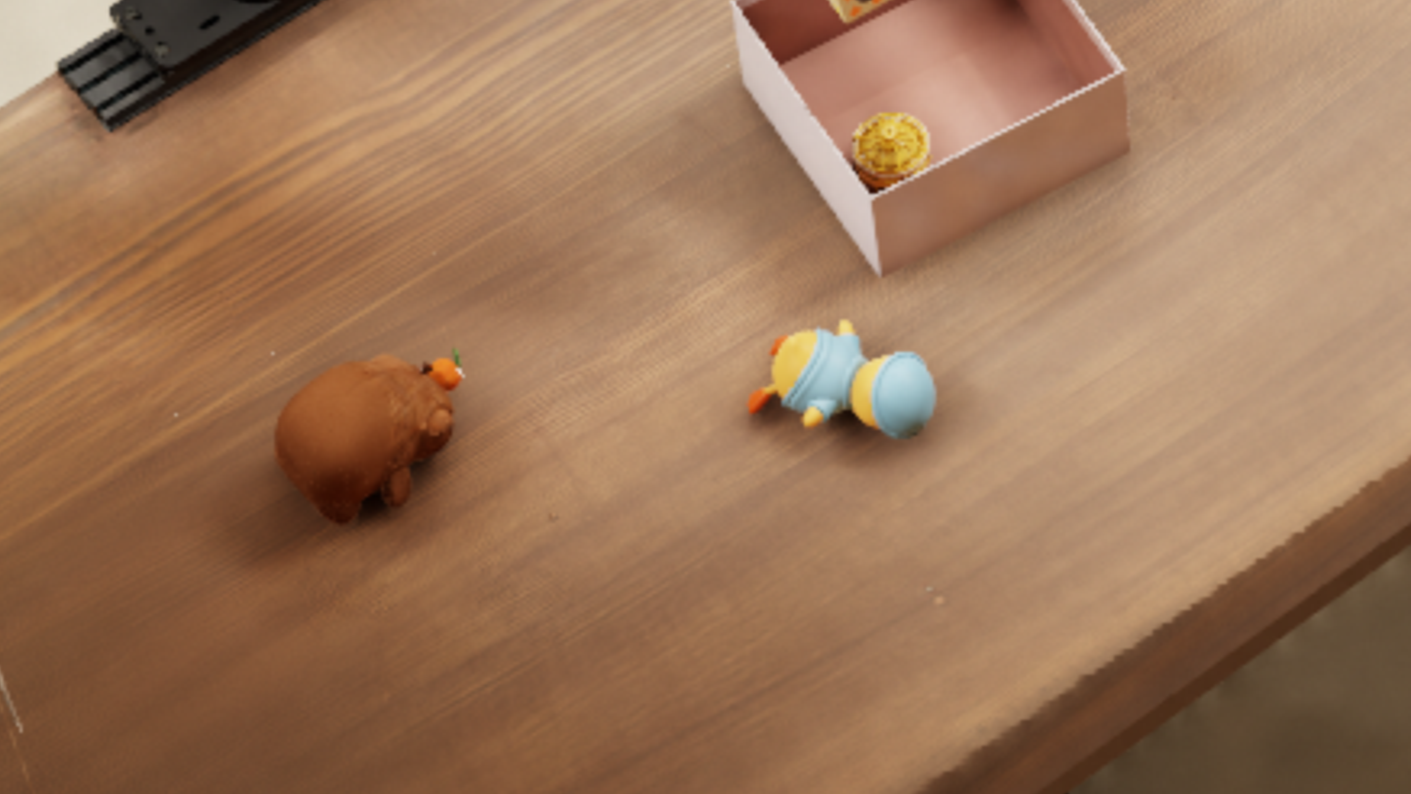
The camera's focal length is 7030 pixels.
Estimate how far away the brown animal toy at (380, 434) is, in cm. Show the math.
Real span ≈ 11.4 cm
Opposite edges: (275, 459), (451, 418)
Apparent span = √((451 - 275)² + (459 - 418)²) = 181 px
Depth = focal length × real span / apparent span = 7030 × 11.4 / 181 = 442.8 cm
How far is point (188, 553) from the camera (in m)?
4.466
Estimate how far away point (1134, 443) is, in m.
4.447
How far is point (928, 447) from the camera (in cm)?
446.0
